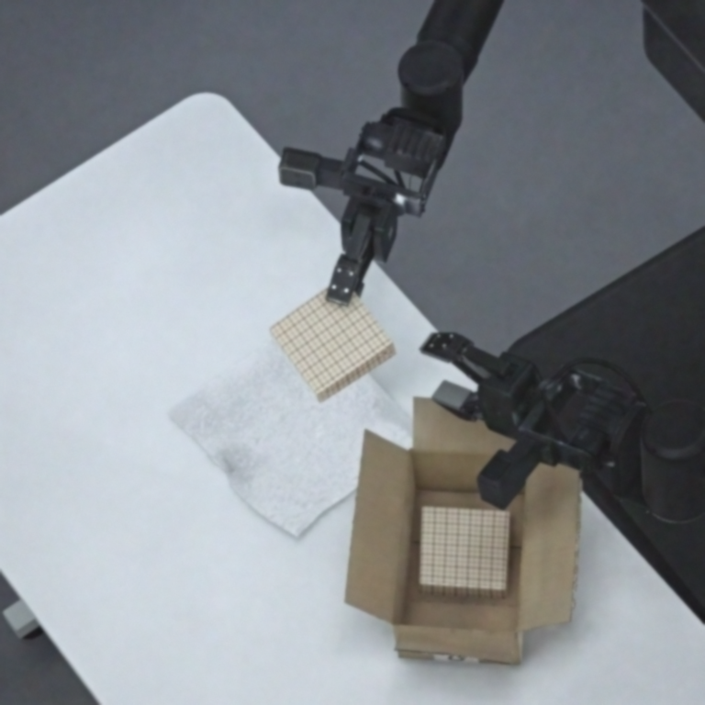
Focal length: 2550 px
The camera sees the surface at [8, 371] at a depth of 3.1 m.
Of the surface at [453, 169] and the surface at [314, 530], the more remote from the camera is the surface at [453, 169].
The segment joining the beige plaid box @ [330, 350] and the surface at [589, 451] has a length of 0.4 m.
